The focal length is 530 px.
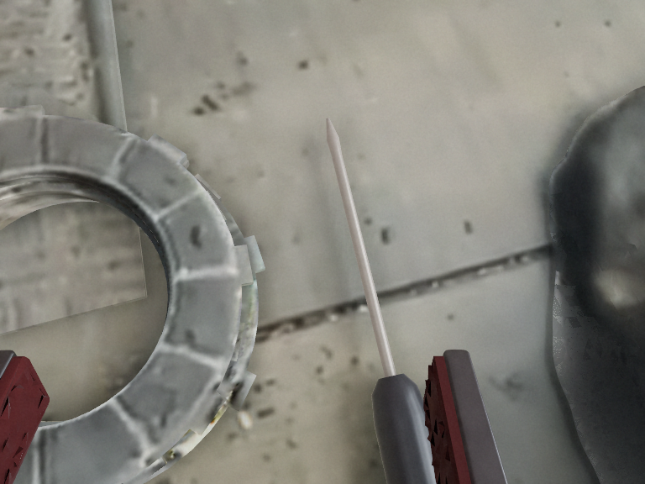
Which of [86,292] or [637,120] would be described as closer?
[86,292]

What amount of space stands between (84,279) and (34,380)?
48 mm

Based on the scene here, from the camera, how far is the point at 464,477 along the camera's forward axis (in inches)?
3.56

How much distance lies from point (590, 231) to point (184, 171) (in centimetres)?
13.8

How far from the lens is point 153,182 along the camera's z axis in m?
0.15

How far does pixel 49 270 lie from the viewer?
0.16 metres

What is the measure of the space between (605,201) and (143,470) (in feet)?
0.55

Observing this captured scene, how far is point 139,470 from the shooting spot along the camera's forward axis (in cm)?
13.4

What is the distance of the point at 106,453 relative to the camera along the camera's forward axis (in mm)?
134

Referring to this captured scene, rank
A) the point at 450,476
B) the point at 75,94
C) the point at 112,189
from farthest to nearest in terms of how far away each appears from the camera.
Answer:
1. the point at 75,94
2. the point at 112,189
3. the point at 450,476

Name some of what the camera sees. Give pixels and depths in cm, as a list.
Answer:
- dark handled thin screwdriver (394, 392): 14.9 cm

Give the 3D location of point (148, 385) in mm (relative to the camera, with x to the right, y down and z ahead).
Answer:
(-46, 38, 140)

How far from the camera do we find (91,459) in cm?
13.3

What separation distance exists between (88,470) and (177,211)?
72mm

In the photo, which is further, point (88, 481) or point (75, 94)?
point (75, 94)

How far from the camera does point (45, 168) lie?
0.15m

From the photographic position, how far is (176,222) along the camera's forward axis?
0.503 ft

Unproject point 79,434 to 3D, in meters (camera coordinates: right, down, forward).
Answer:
(-0.062, 0.049, 0.134)
